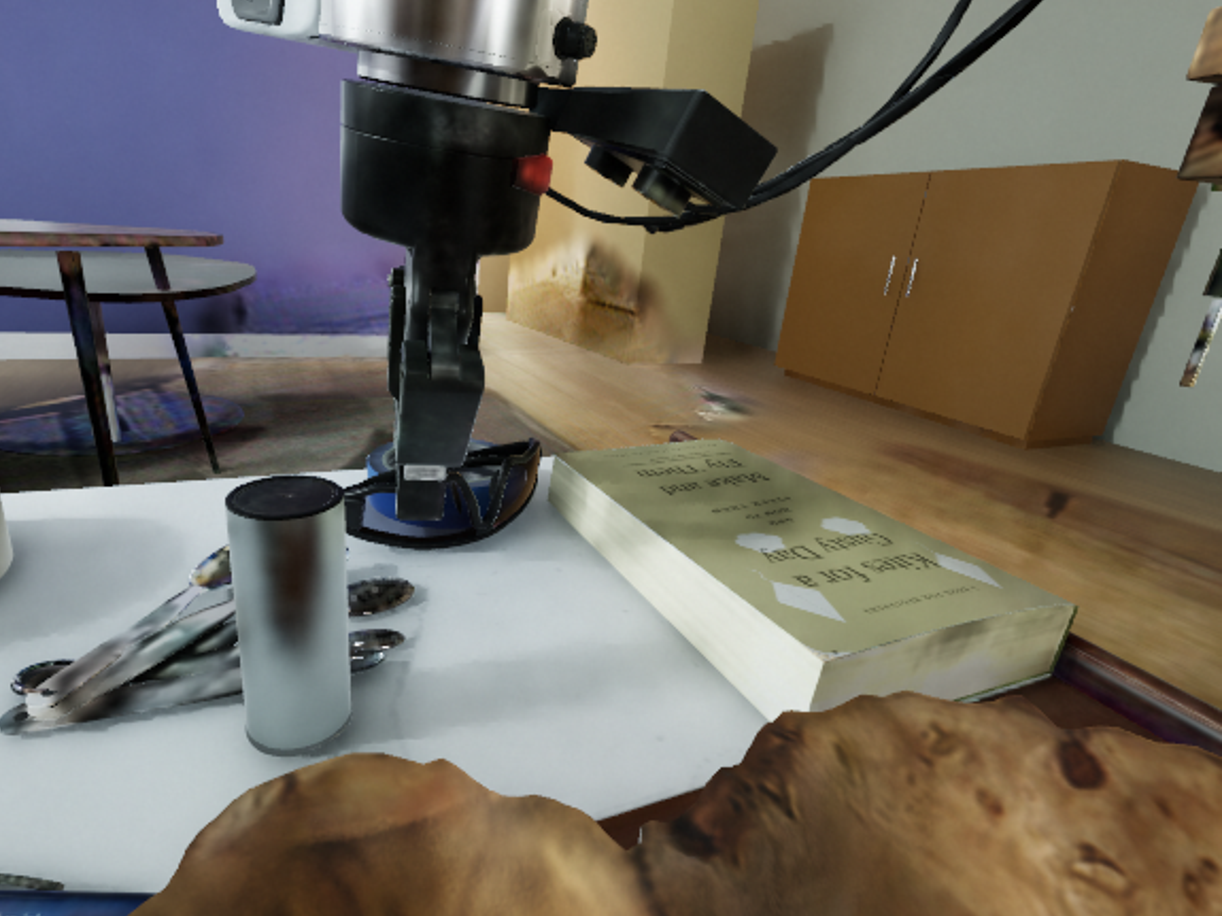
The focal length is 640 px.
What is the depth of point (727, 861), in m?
0.120
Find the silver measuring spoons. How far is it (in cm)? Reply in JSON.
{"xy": [88, 691], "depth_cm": 20.5}
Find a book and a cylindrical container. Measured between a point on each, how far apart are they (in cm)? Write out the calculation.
Book: pixel (778, 602), depth: about 23.6 cm
Cylindrical container: pixel (304, 591), depth: about 17.9 cm
Gap in the image plane: about 15.5 cm
Depth gap = 23.6 - 17.9 = 5.7 cm
Distance = sqrt(gap in the image plane^2 + depth gap^2) = sqrt(15.5^2 + 5.7^2) = 16.5 cm
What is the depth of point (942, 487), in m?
1.745
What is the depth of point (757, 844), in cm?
12.4
